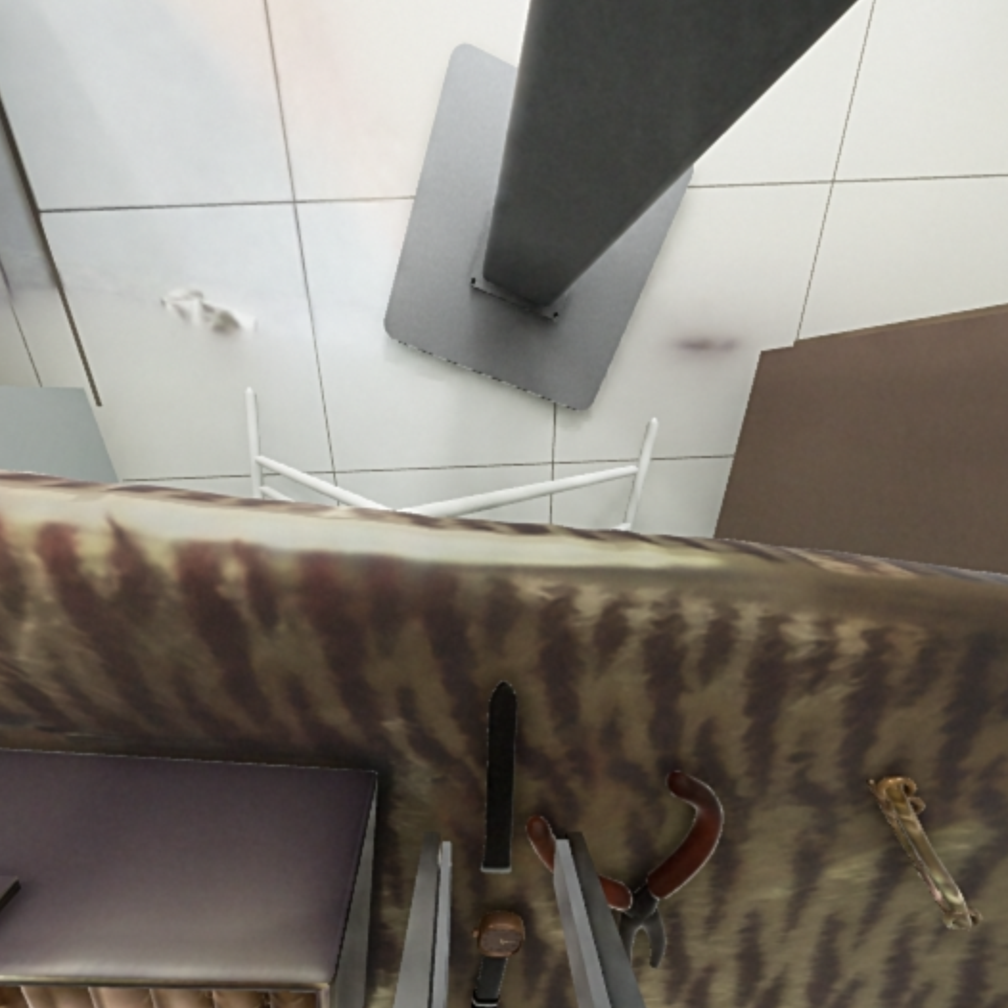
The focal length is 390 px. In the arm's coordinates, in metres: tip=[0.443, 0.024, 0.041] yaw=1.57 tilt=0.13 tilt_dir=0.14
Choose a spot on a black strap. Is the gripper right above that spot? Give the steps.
Black strap: at (499, 710)
Going straight down, the gripper lands at: (492, 744)
Offset right in the image ~ 0.002 m
Offset up in the image ~ 0.017 m
Image right, in the arm's axes = (cos(yaw), sin(yaw)) = (cos(1.57), sin(1.57)) = (0.001, 1.000)
Image up, in the arm's axes = (-sin(yaw), cos(yaw)) = (-1.000, 0.001)
Move = offset right * image right + offset up * image up = 0.002 * (0.001, 1.000) + 0.017 * (-1.000, 0.001) = (-0.017, 0.002) m
New position = tip + move = (0.443, 0.024) + (-0.017, 0.002) = (0.426, 0.026) m
Distance to move = sqrt((-0.017)**2 + 0.002**2) = 0.017 m
Lined up (within 0.02 m)? 0.017 < 0.02, so yes
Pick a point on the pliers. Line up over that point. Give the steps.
Pliers: at (629, 903)
Going straight down, the gripper lands at: (492, 744)
Offset right in the image ~ 0.057 m
Offset up in the image ~ -0.082 m
Image right, in the arm's axes = (cos(yaw), sin(yaw)) = (cos(1.57), sin(1.57)) = (0.001, 1.000)
Image up, in the arm's axes = (-sin(yaw), cos(yaw)) = (-1.000, 0.001)
Move = offset right * image right + offset up * image up = 0.057 * (0.001, 1.000) + (-0.082) * (-1.000, 0.001) = (0.082, 0.057) m
New position = tip + move = (0.443, 0.024) + (0.082, 0.057) = (0.525, 0.081) m
Distance to move = sqrt(0.082**2 + 0.057**2) = 0.100 m
Lined up before the move (within 0.02 m)? 0.100 >= 0.02, so no
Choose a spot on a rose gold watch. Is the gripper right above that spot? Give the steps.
Rose gold watch: at (495, 939)
Going straight down, the gripper lands at: (492, 744)
Offset right in the image ~ 0.003 m
Offset up in the image ~ -0.110 m
Image right, in the arm's axes = (cos(yaw), sin(yaw)) = (cos(1.57), sin(1.57)) = (0.001, 1.000)
Image up, in the arm's axes = (-sin(yaw), cos(yaw)) = (-1.000, 0.001)
Move = offset right * image right + offset up * image up = 0.003 * (0.001, 1.000) + (-0.110) * (-1.000, 0.001) = (0.110, 0.003) m
New position = tip + move = (0.443, 0.024) + (0.110, 0.003) = (0.553, 0.027) m
Distance to move = sqrt(0.110**2 + 0.003**2) = 0.110 m
Lined up (within 0.02 m)? 0.110 >= 0.02, so no
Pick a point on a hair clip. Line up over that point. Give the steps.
Hair clip: at (955, 913)
Going straight down, the gripper lands at: (492, 744)
Offset right in the image ~ 0.177 m
Offset up in the image ~ -0.073 m
Image right, in the arm's axes = (cos(yaw), sin(yaw)) = (cos(1.57), sin(1.57)) = (0.001, 1.000)
Image up, in the arm's axes = (-sin(yaw), cos(yaw)) = (-1.000, 0.001)
Move = offset right * image right + offset up * image up = 0.177 * (0.001, 1.000) + (-0.073) * (-1.000, 0.001) = (0.073, 0.177) m
New position = tip + move = (0.443, 0.024) + (0.073, 0.177) = (0.516, 0.201) m
Distance to move = sqrt(0.073**2 + 0.177**2) = 0.191 m
Lined up before the move (within 0.02 m)? 0.191 >= 0.02, so no
